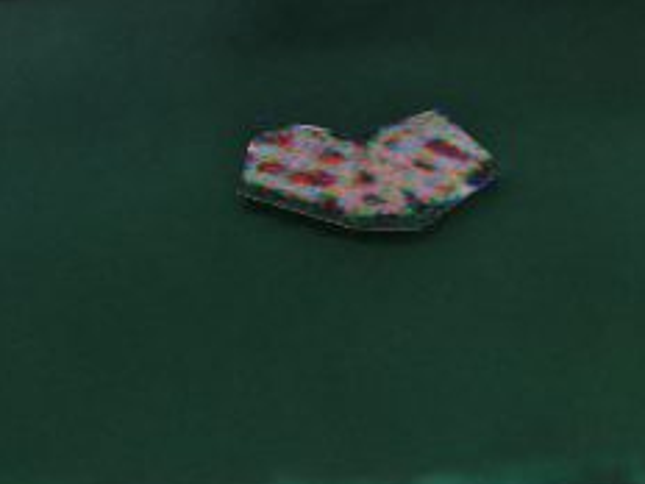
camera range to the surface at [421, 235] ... 5.3 inches
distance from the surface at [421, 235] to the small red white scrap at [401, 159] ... 0.7 inches
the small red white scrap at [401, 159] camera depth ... 5.7 inches
